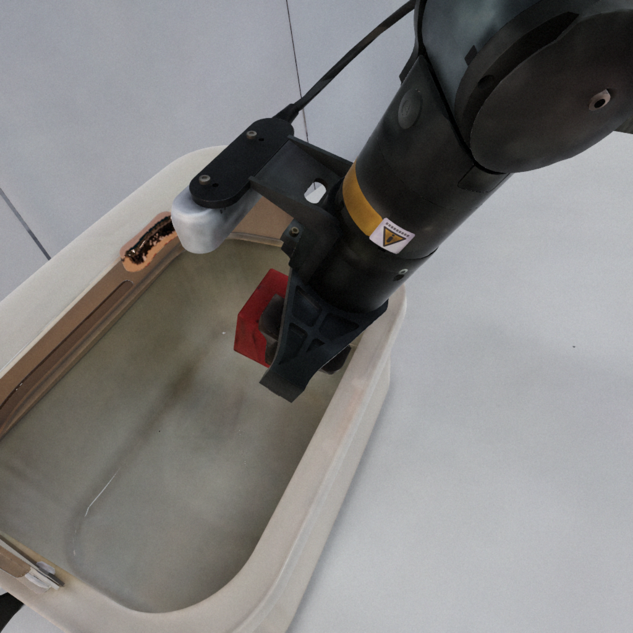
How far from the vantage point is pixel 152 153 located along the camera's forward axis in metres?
0.526

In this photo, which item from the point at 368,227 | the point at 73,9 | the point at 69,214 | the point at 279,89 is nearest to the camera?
the point at 368,227

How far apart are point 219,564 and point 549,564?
260 mm

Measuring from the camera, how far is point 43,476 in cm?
38.6

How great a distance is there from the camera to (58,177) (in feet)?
1.513

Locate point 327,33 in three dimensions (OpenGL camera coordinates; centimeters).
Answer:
(1.5, 39.8, -64.8)

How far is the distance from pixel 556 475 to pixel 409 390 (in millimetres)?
148

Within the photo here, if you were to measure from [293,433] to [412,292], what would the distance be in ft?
0.770

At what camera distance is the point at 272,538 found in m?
0.261

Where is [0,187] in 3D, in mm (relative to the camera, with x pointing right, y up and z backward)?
(-293, 120, -428)

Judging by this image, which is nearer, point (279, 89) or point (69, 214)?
point (69, 214)

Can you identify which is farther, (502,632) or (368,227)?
(502,632)

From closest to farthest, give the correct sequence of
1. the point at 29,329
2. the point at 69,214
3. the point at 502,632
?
the point at 29,329 → the point at 502,632 → the point at 69,214

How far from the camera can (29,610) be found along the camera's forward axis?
0.381m

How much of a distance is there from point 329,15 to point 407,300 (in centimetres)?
41.4

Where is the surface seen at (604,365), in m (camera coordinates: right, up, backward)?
(0.289, -0.049, -0.463)

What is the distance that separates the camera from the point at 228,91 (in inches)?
22.29

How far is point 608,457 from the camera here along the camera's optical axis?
39.9 centimetres

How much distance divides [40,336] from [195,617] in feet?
0.536

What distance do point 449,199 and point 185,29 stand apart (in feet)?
1.487

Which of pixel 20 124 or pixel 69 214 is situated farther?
pixel 69 214

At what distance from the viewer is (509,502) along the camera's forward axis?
386 millimetres

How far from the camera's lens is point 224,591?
0.245 m
